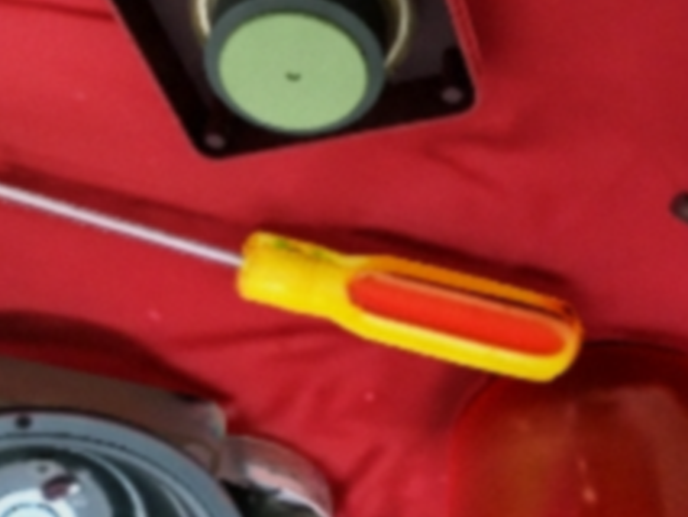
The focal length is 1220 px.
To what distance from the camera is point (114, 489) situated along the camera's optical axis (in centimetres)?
40.0

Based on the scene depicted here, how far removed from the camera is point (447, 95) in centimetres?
26.3

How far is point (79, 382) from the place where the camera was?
1.244 ft

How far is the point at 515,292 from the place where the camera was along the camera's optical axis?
1.065ft

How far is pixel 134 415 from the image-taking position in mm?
376

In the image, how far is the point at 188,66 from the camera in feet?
0.92

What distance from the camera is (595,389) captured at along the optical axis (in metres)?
0.33

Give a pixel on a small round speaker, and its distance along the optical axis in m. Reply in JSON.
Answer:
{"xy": [353, 17], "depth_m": 0.240}

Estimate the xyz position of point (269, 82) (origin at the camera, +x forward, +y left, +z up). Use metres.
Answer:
(0.252, 0.015, 0.036)

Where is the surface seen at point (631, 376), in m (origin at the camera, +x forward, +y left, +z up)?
(0.336, -0.079, -0.032)

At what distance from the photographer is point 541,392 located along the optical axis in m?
0.34
